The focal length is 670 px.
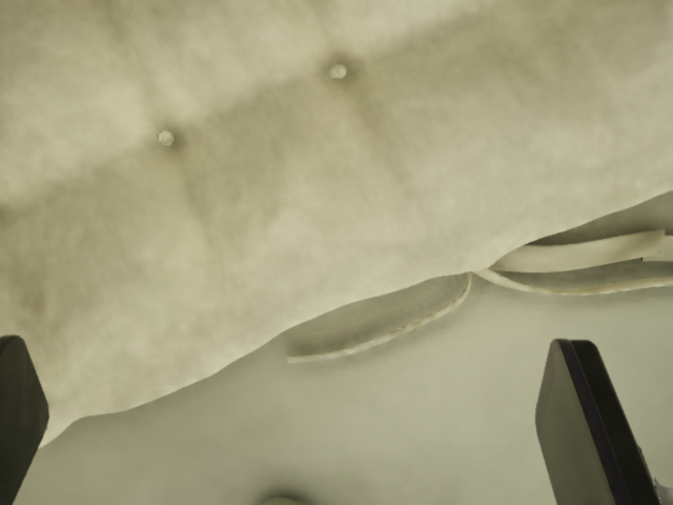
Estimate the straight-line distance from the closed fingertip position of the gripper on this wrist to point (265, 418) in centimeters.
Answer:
17.2

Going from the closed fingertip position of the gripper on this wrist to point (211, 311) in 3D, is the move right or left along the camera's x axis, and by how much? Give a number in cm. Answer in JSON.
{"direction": "left", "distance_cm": 3.2}

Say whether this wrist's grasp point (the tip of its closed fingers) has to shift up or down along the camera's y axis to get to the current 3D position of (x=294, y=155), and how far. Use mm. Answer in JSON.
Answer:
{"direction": "up", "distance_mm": 44}

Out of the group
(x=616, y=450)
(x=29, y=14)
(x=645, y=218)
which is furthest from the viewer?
(x=645, y=218)

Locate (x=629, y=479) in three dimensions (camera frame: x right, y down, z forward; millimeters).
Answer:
(37, 29, 84)

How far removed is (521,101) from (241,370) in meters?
0.157

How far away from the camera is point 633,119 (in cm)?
21.2

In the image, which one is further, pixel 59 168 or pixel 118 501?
pixel 118 501

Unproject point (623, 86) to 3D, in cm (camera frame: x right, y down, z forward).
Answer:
(9.0, -5.2, 20.9)

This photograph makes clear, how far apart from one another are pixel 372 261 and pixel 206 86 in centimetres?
7.6

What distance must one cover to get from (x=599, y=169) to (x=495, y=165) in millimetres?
38

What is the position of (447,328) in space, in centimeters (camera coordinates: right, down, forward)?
(4.7, 3.2, 28.3)

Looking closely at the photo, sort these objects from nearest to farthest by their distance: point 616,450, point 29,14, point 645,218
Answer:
point 616,450
point 29,14
point 645,218

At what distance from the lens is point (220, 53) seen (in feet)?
0.660

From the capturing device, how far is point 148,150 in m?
0.216

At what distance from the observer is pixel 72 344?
0.209 metres

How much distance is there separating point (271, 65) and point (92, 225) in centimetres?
7.4

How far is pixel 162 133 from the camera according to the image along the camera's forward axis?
0.206 meters

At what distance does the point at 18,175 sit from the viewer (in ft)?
0.687

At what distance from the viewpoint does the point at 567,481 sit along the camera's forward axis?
10.1cm

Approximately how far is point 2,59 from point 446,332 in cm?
19.2

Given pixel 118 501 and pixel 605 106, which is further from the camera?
pixel 118 501

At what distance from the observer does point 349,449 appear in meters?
0.289

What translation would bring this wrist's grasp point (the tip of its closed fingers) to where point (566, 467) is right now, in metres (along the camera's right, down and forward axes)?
(0.043, 0.018, -0.023)

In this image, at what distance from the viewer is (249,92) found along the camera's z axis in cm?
20.8

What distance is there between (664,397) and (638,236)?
75mm

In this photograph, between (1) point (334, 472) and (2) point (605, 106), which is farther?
(1) point (334, 472)
